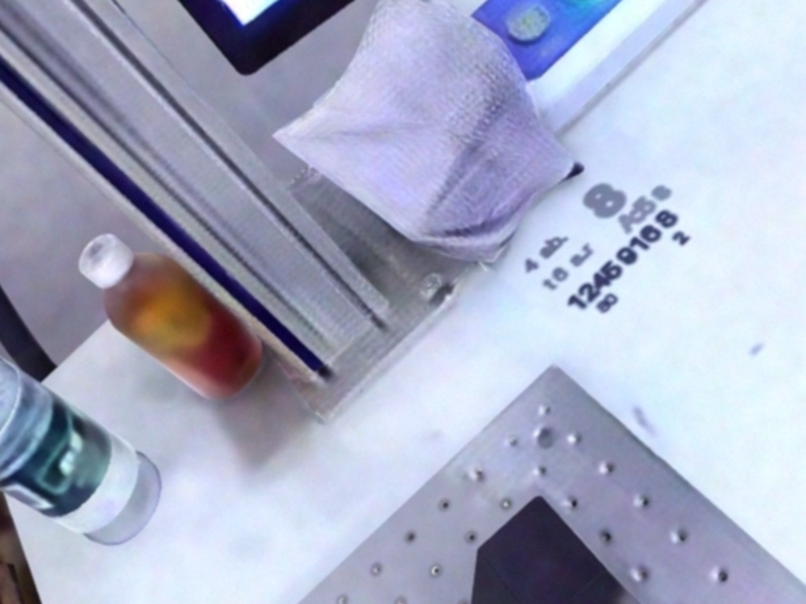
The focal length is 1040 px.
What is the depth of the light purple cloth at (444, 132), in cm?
70.1
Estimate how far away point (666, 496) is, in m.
0.490
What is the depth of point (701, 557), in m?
0.466
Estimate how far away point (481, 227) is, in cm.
60.9
